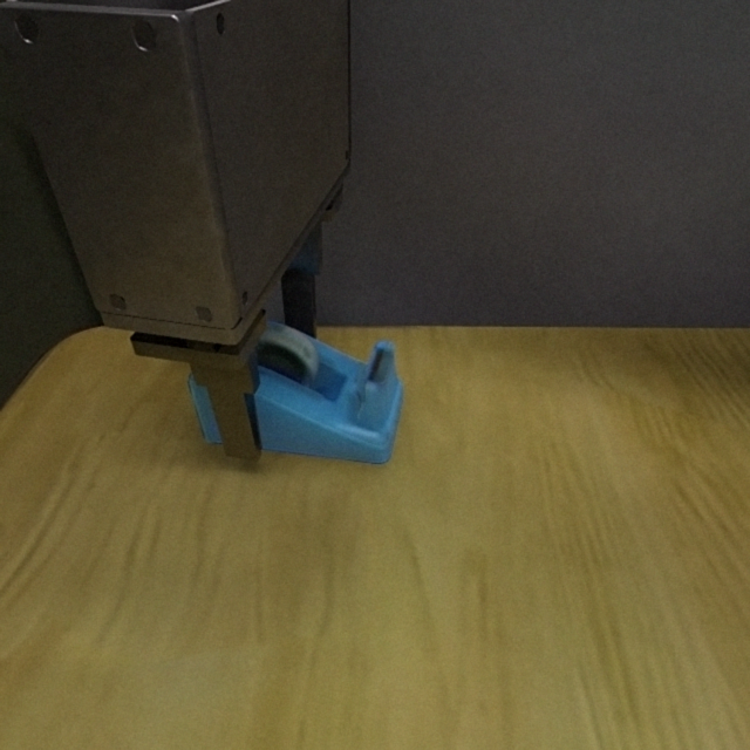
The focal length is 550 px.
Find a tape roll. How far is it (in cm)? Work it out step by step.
Location: (277, 352)
Edge pixels: (280, 374), (299, 332)
Size in the image = √((299 - 280)² + (374 - 332)²) = 46 px
Actual size ≈ 2.2 cm
Depth = focal length · actual size / size in the image = 550 · 2.2 / 46 = 26.3 cm
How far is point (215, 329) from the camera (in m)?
0.159
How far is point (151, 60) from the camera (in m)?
0.115
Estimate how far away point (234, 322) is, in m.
0.157
